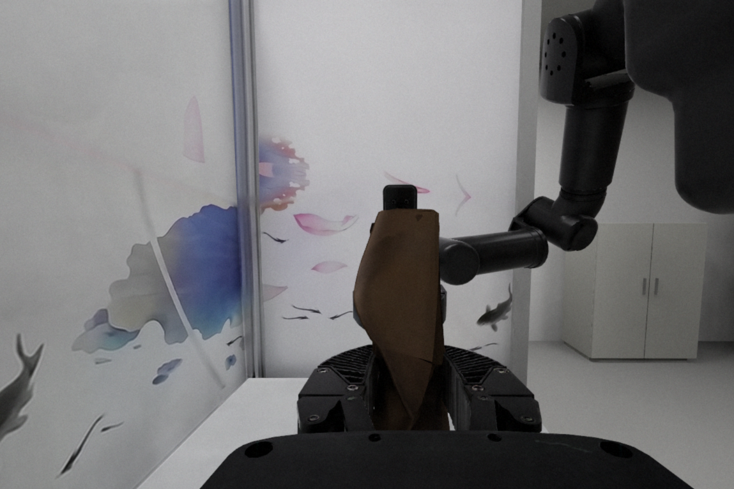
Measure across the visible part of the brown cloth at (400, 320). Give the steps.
Physical size ≈ 4.1 cm
Opposite edges: (360, 322), (442, 318)
Size in pixels = √((442 - 360)² + (322 - 318)²) = 82 px
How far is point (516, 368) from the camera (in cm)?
78.8
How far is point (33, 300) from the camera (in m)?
0.328
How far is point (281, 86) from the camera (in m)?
0.749
